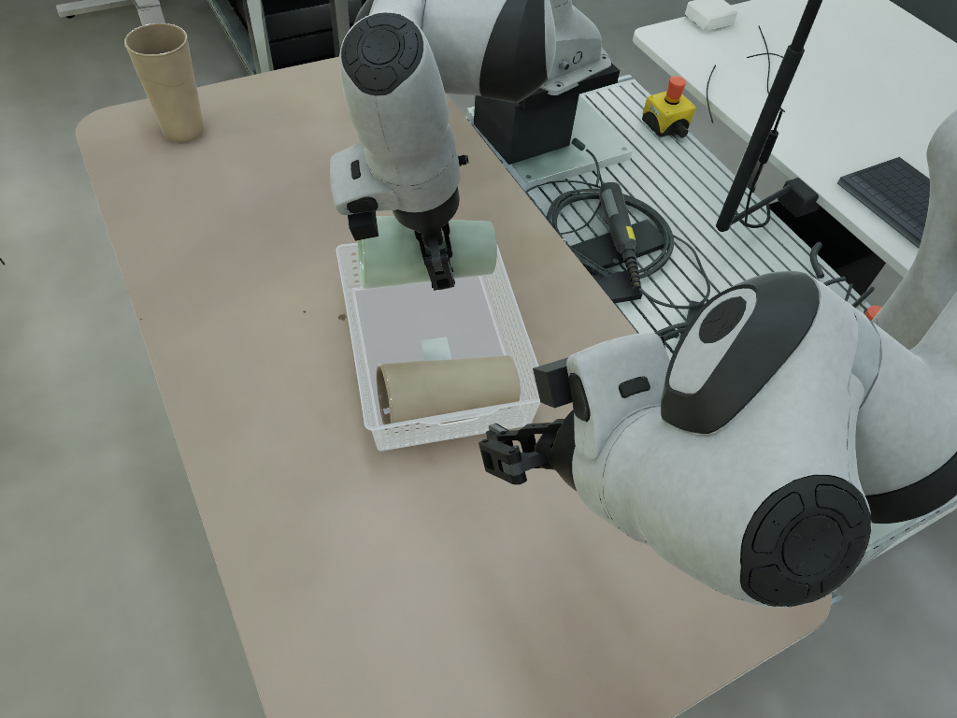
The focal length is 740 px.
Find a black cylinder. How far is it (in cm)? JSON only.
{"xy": [619, 233], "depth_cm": 128.6}
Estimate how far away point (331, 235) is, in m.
1.09
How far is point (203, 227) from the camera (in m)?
1.08
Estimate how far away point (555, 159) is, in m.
1.44
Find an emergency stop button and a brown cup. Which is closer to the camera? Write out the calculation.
Emergency stop button: at (668, 110), depth ≈ 149.3 cm
Brown cup: at (170, 48), depth ≈ 114.0 cm
Compare the depths: 114.0 < 149.3
Closer: brown cup
